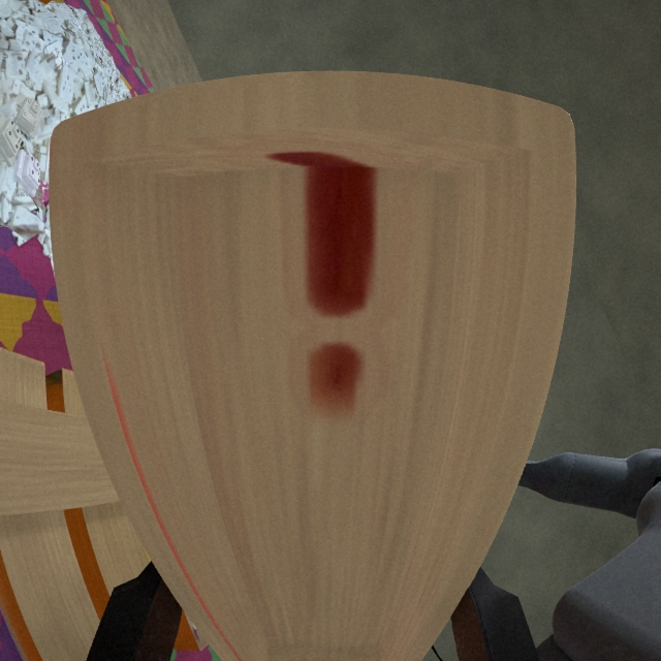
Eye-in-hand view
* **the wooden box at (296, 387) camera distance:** 81 mm
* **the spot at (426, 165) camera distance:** 59 mm
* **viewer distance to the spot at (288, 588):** 110 mm
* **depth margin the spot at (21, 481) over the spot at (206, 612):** 76 mm
